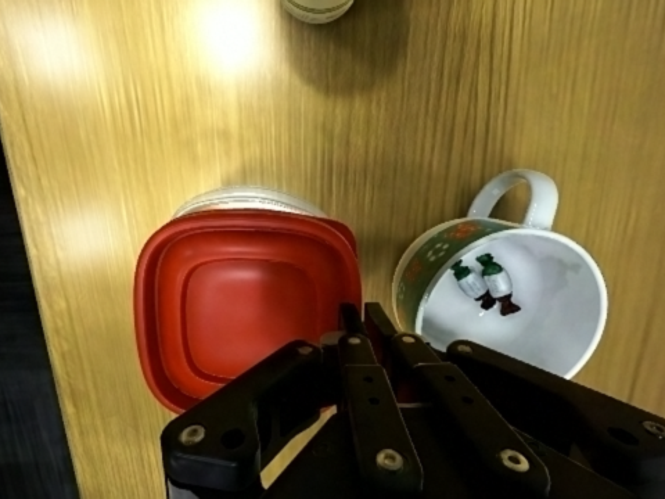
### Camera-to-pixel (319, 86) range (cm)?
About 25.5 cm

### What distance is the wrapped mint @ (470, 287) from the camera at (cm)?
About 28.5 cm

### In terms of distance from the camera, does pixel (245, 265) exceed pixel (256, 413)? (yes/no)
Yes

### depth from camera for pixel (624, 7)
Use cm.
About 26.7 cm

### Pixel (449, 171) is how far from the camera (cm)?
About 28.1 cm

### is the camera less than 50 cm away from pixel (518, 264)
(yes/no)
Yes

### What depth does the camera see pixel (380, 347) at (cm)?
About 13.9 cm

